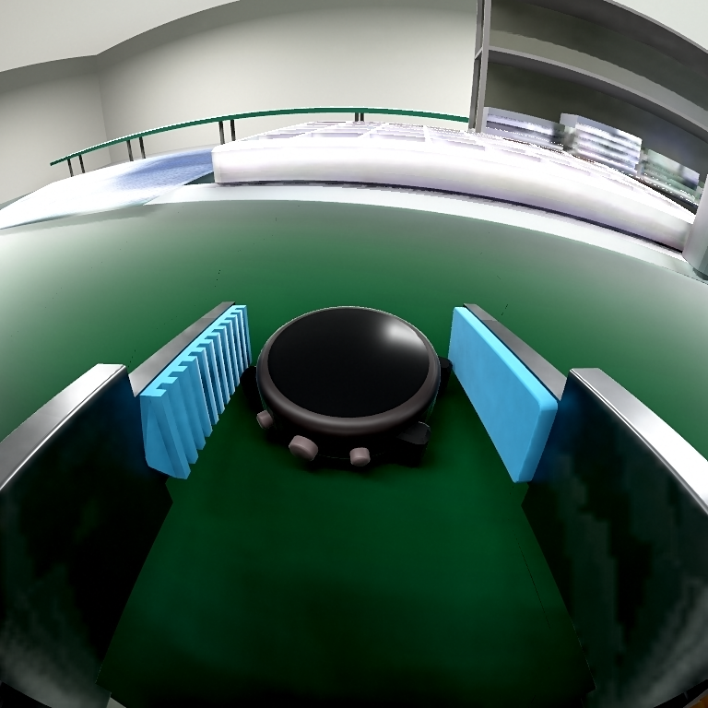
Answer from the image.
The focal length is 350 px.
The point at column 275, row 554 or the white compartment tray @ column 583, row 189, which one's closer? -> point at column 275, row 554
What's the 3D distance the white compartment tray @ column 583, row 189 to the point at column 323, row 439 (mm)? -> 259
Using depth, how far is the point at column 403, row 205 from the black watch case @ column 334, row 395 (mm)? -> 186
How far from the camera would you say the black watch case @ column 334, row 395 is (mm)? -> 72
Estimate depth: the point at column 268, row 348. Give it in mm. -> 84
please estimate depth for the point at column 41, row 270
Give it in mm. -> 167
quick check: the point at column 403, row 205 or the point at column 323, row 439 closer to cam? -> point at column 323, row 439
Compute the depth of the point at column 425, row 479 in camera coordinates. Give it in mm. -> 74
